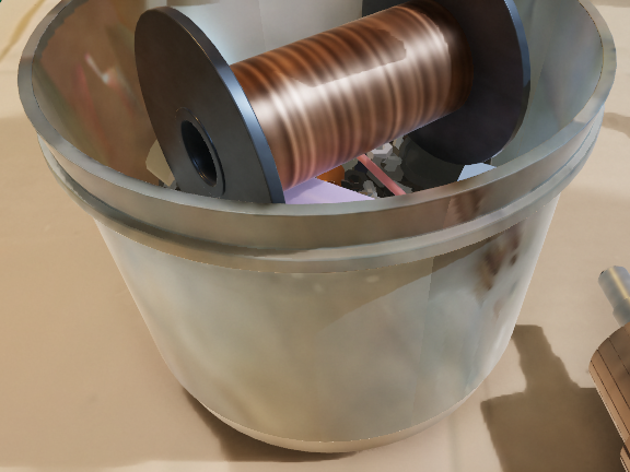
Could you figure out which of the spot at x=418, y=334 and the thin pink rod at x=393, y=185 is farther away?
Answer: The thin pink rod at x=393, y=185.
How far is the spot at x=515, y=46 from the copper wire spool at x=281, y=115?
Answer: 5.0 centimetres.
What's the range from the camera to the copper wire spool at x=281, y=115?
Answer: 12.3 centimetres.
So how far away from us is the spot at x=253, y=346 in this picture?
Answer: 12.0 centimetres.
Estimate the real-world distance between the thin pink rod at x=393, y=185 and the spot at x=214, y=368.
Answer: 6.2 centimetres.
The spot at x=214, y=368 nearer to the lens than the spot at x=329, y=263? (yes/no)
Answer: No.
